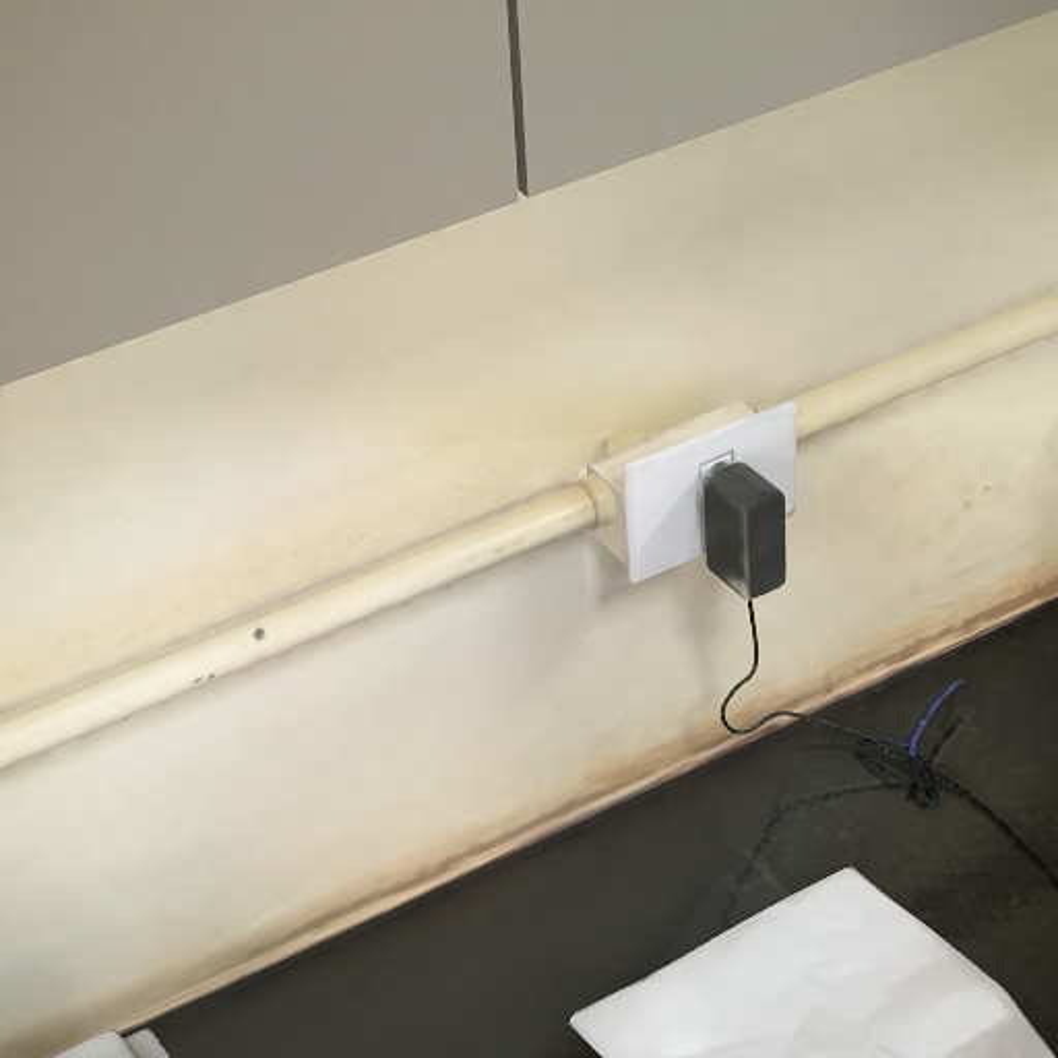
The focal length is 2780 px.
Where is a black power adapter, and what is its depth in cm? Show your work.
Pixel: (736, 513)
Opposite edges: (742, 463), (747, 599)
Size in the image = √((747 − 742)² + (599 − 463)²) = 136 px
True size ≈ 7.4 cm
Depth = focal length × true size ÷ size in the image = 2780 × 7.4 ÷ 136 = 151.3 cm
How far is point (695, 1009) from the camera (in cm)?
145.2
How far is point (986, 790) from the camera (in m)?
1.687
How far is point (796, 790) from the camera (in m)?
1.695
